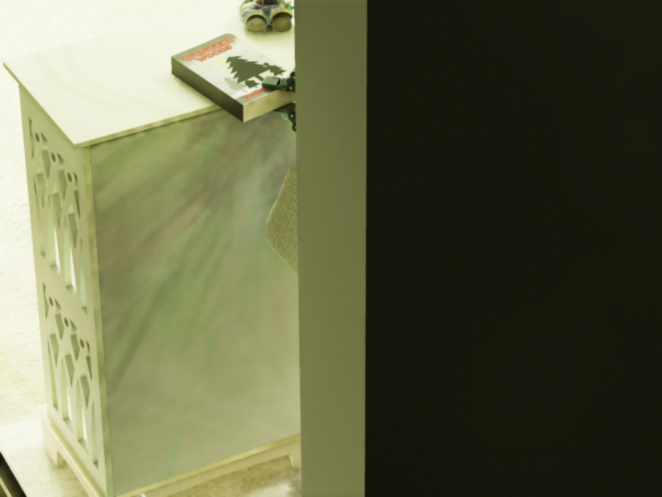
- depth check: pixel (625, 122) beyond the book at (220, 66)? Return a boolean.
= false
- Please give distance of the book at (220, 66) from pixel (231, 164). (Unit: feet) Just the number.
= 0.5
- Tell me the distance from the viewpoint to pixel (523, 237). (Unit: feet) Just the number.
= 6.7
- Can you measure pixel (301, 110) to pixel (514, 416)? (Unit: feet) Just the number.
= 1.2
